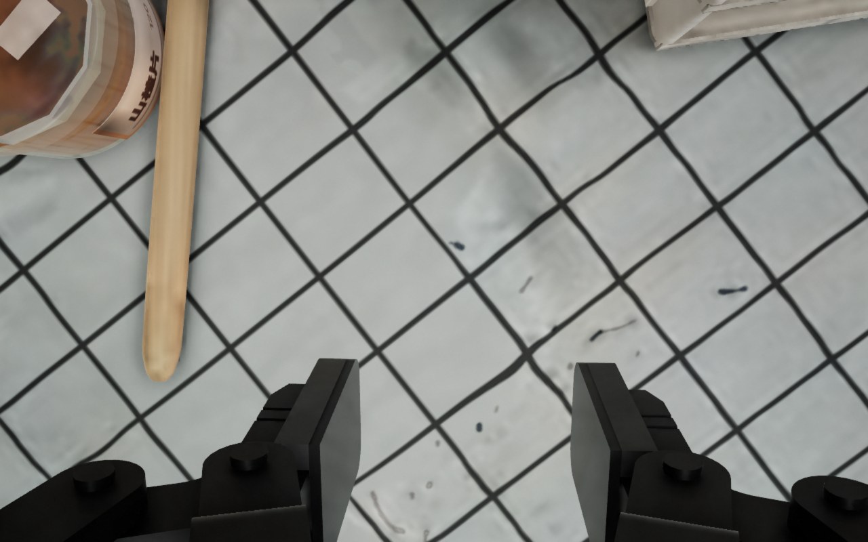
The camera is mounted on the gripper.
How big is the sideways gap from the hand to the wooden stick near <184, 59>, and which way? Answer: Left by 10.9 centimeters
How far would the fingers have to move in a straight line to touch pixel <158, 114>? Answer: 23.7 centimeters
Please state the horizontal and vertical adjustment that aligns the gripper's axis with pixel <205, 182>. Answer: Left by 10.6 centimeters, then up by 1.1 centimeters
